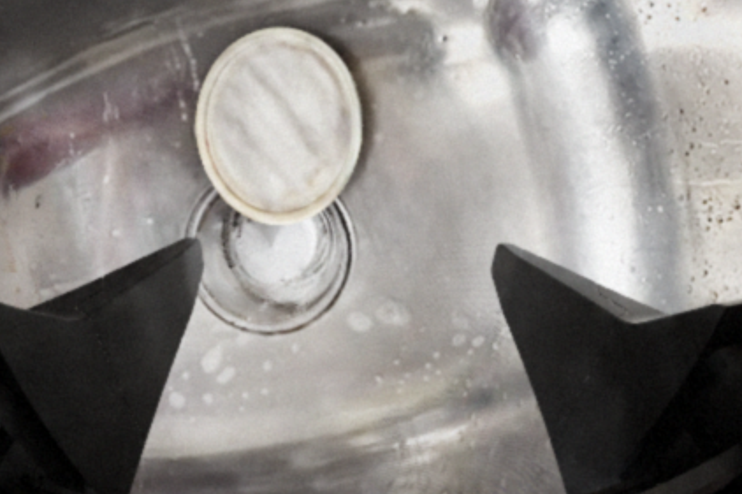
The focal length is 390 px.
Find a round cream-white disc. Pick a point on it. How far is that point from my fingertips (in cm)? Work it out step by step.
Where the fingertips would meet: pixel (351, 258), depth ~ 11.0 cm
Round cream-white disc: pixel (296, 164), depth ~ 19.5 cm
Ahead = object depth - fingertip depth = 19.5 - 11.0 = 8.5 cm
Right of the fingertips ~ -2.1 cm
Down from the fingertips ~ -4.2 cm
Total distance = sqrt(ahead**2 + right**2 + down**2) = sqrt(8.5**2 + (-2.1)**2 + (-4.2)**2) = 9.7 cm
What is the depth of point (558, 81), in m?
0.19
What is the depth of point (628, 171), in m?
0.18
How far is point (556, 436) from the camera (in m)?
0.07
